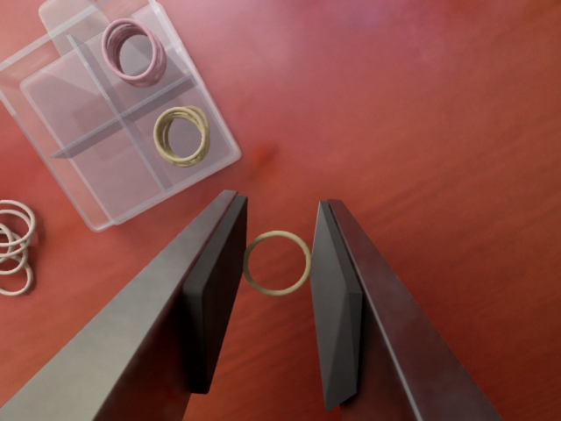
> What depth would a depth sensor at the camera report for the cream hair tie at pixel (296, 285)? Give it in cm.
About 7.6 cm.
> Find the depth of the pink hair tie at pixel (142, 77). Give it in cm.
About 9.4 cm.
> Can you estimate how far the surface at (268, 305) is from the surface at (515, 266)? Give it in cm.
About 11.7 cm.
> Length of the straight line joining the cream hair tie at pixel (296, 285) and the pink hair tie at pixel (142, 77)? Give it in cm.
About 9.2 cm.
